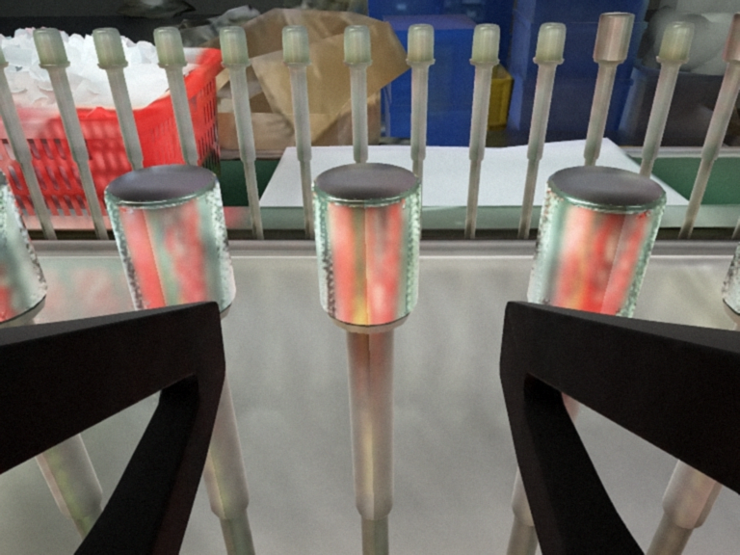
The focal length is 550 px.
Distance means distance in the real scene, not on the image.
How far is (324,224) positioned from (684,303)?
425 mm

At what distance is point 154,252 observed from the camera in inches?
4.89

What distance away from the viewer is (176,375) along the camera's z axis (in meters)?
0.075

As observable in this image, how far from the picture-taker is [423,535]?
27.8 centimetres

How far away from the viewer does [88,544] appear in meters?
0.068

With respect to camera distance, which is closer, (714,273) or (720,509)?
(720,509)

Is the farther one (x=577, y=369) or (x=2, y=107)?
(x=2, y=107)

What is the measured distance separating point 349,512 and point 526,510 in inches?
5.38

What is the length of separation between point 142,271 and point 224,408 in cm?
5.3

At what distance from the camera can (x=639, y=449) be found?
0.323m

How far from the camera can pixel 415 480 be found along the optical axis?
1.005ft

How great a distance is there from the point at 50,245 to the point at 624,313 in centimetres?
54.5

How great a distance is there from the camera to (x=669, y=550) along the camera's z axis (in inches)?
7.44

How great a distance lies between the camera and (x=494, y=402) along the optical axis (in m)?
0.358

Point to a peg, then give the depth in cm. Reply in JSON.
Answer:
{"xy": [107, 55], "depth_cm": 44.5}

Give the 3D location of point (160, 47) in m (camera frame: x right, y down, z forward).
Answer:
(-0.168, -0.184, 0.443)

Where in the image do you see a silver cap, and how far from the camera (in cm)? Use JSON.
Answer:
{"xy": [351, 211], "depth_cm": 11.9}

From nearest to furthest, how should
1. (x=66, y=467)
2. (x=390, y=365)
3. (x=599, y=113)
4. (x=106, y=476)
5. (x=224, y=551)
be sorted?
(x=390, y=365) → (x=66, y=467) → (x=224, y=551) → (x=106, y=476) → (x=599, y=113)

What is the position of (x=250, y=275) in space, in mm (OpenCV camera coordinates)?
(-108, -2, 500)
